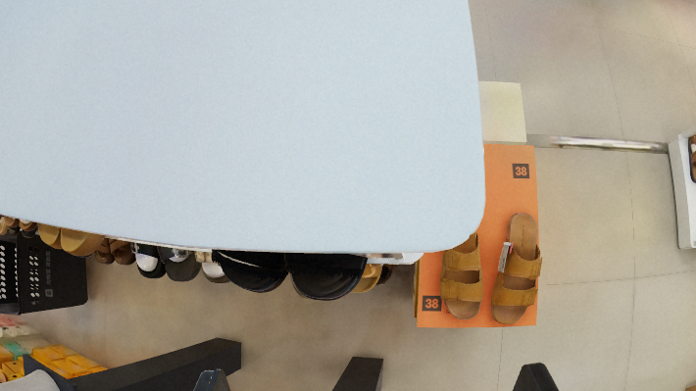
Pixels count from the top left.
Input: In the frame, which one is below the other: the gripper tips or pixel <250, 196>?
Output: In the frame, the gripper tips are below pixel <250, 196>.
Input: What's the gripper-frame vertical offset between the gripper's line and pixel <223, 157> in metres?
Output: Pixel <223, 157> is 0.05 meters up.
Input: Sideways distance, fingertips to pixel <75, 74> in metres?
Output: Something like 0.18 meters left.
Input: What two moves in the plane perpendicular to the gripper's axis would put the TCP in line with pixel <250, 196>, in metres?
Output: The gripper should go 0.05 meters left and 0.04 meters up.
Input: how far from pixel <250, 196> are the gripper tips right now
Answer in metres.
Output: 0.08 meters, roughly.
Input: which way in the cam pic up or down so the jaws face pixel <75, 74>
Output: Up from the camera's view.
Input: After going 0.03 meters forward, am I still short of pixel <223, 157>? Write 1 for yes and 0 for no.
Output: 1
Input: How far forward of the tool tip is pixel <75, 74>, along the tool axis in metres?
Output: I'd say 0.10 meters.
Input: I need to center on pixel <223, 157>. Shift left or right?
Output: The answer is left.
